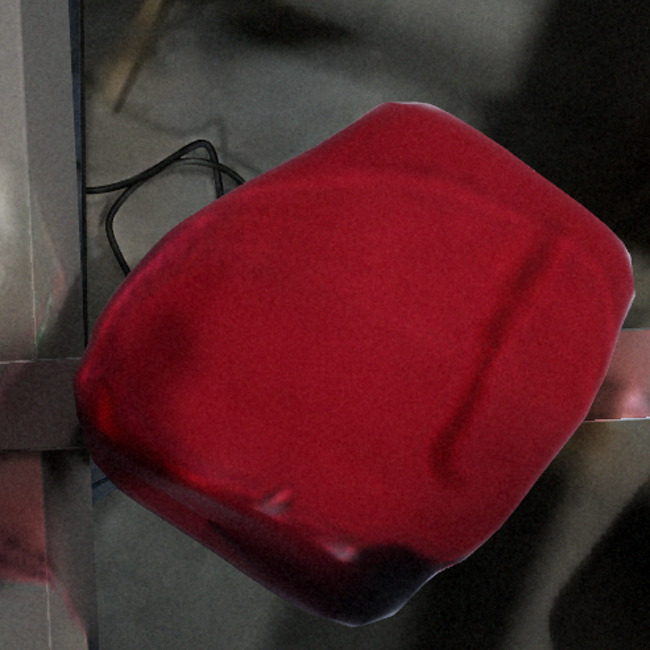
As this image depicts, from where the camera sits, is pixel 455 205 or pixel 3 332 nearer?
pixel 455 205

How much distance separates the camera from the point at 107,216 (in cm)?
99.7

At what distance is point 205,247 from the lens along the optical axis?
0.23 metres

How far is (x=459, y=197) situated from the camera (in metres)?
0.22

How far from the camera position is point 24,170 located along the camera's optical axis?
0.27 m

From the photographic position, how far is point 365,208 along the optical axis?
0.750ft

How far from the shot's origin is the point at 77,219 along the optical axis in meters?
0.32

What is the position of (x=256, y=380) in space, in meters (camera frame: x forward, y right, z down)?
(0.220, -0.019, 0.015)

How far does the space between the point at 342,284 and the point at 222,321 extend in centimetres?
3.5

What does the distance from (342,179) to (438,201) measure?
1.15 inches

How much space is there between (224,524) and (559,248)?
126 mm

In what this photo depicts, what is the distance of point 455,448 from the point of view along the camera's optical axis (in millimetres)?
232

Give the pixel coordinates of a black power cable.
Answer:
(206, 144)

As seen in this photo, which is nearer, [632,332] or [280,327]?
[280,327]

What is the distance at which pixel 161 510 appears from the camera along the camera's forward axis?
249 mm

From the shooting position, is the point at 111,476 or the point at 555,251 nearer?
the point at 555,251

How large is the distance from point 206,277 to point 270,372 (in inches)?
1.29

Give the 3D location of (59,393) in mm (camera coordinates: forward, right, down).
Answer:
(258, -86, 22)
